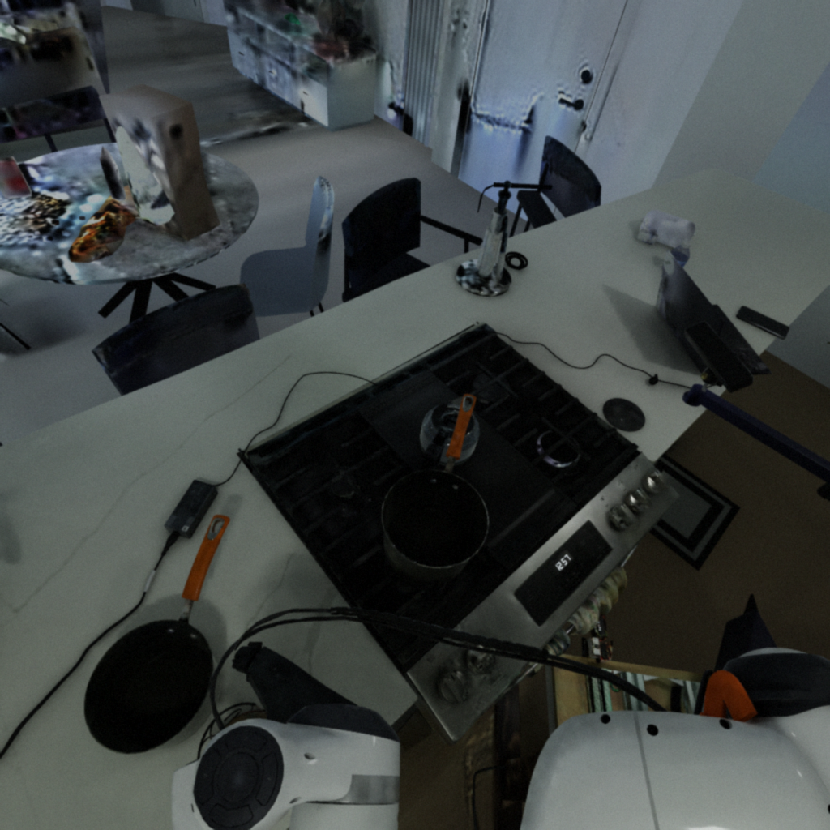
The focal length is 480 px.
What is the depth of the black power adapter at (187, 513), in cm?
91.8
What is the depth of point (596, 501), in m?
1.075
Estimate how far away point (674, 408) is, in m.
1.293
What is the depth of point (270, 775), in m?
0.375
